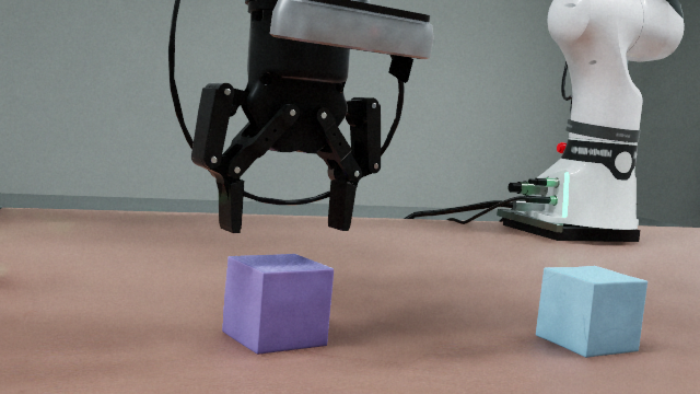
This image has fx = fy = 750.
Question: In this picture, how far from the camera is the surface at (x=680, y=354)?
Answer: 625 millimeters.

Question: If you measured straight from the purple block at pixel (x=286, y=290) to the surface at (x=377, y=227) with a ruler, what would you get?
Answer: 694 millimeters.

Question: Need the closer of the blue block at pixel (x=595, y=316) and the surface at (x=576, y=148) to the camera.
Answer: The blue block at pixel (x=595, y=316).

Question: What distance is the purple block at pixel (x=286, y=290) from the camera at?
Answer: 541 millimeters.

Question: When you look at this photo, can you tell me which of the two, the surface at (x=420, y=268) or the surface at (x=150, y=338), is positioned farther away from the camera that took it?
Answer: The surface at (x=420, y=268).

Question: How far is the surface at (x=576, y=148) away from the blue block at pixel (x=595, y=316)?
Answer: 693 millimeters.

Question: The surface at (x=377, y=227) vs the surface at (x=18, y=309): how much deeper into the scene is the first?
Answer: 627 millimeters.

